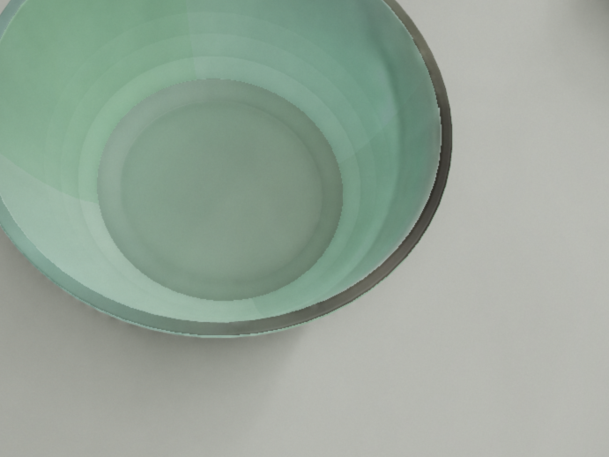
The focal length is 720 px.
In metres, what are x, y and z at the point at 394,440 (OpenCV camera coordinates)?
(0.037, 0.087, 0.294)

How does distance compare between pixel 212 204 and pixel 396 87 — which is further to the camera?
pixel 212 204

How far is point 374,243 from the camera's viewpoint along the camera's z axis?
0.276 metres

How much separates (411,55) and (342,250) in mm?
85

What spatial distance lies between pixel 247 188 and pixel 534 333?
14.3cm

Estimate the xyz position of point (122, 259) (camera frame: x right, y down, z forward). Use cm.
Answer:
(-7.5, 1.3, 29.9)

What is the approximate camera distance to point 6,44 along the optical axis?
0.826 feet

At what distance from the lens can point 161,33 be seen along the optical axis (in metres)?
0.311

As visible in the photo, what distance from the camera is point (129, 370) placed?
29.2 centimetres

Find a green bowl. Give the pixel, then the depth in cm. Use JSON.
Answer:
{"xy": [275, 167], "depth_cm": 32.7}

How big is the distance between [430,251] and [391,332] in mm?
42

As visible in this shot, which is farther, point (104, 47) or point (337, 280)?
point (104, 47)

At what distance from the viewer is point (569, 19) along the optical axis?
37.8 cm

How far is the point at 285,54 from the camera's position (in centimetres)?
31.9

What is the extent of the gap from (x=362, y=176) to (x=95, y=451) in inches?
6.06

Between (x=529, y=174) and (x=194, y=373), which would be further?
(x=529, y=174)

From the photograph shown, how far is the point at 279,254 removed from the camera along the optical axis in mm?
313

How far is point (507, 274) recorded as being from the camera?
0.324 metres
